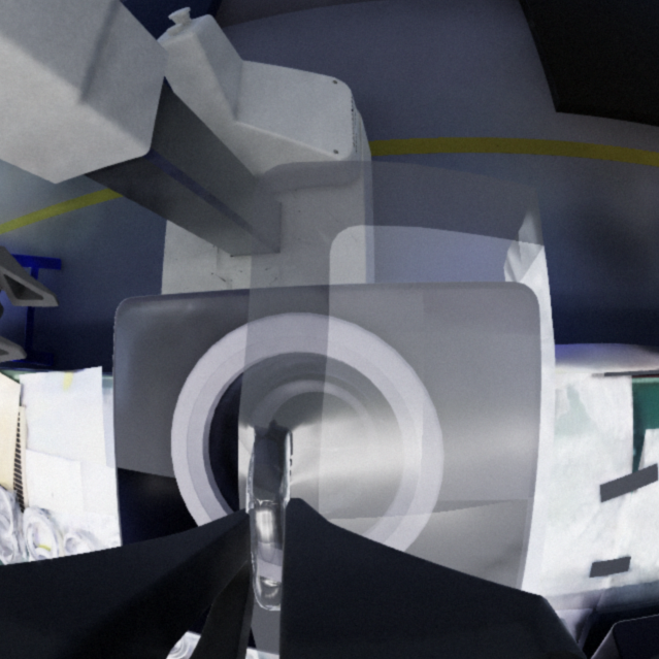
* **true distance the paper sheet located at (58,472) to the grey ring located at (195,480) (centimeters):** 48
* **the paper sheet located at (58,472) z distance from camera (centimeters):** 45
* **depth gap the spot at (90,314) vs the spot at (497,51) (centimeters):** 23
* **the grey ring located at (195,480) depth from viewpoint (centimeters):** 12
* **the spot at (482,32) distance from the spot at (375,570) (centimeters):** 156
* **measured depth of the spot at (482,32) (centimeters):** 108
